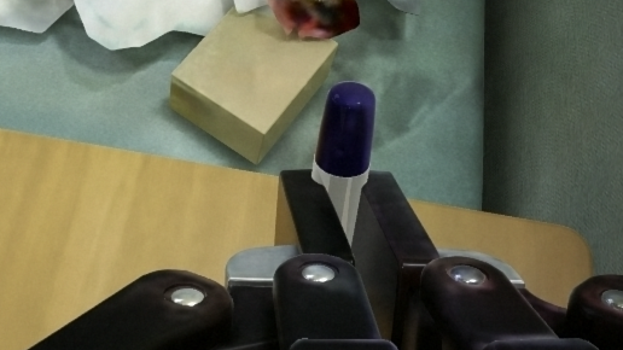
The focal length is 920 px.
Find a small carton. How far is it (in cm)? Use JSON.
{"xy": [234, 74], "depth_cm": 77.1}
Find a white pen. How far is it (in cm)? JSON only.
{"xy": [348, 161], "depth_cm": 15.5}
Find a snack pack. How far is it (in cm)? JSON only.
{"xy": [327, 12], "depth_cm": 77.2}
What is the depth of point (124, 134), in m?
0.81
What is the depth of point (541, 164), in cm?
77.3
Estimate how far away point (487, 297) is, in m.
0.12
